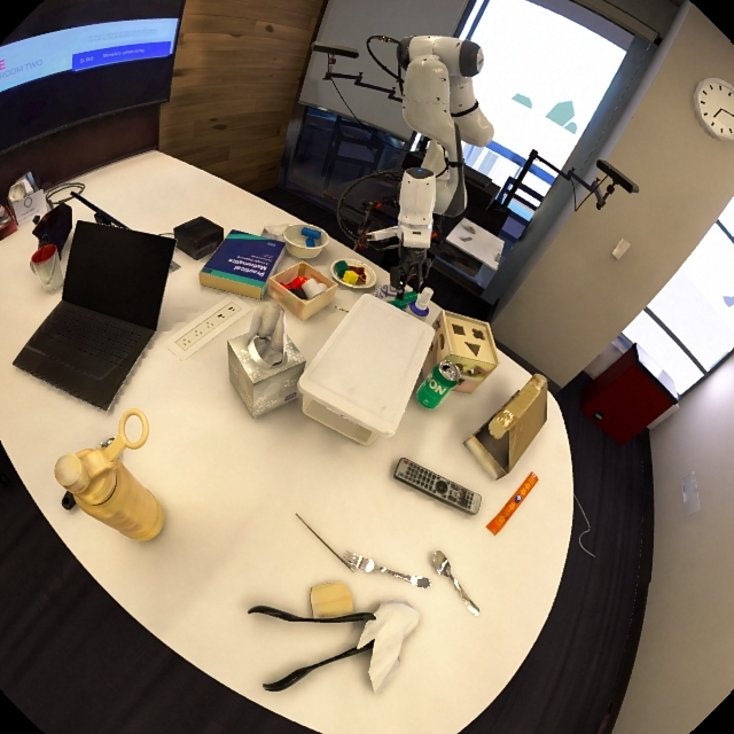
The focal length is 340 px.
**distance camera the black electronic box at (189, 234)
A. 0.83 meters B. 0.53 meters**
A

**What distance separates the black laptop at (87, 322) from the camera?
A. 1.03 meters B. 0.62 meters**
B

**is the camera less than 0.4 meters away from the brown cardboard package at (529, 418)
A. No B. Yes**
A

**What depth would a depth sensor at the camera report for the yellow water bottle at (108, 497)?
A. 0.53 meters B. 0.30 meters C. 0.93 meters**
B

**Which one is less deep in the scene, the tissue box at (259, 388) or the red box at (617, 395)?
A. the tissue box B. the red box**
A

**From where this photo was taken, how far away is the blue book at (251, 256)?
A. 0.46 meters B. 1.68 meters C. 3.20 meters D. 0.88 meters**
D

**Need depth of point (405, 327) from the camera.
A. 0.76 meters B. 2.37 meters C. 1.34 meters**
A

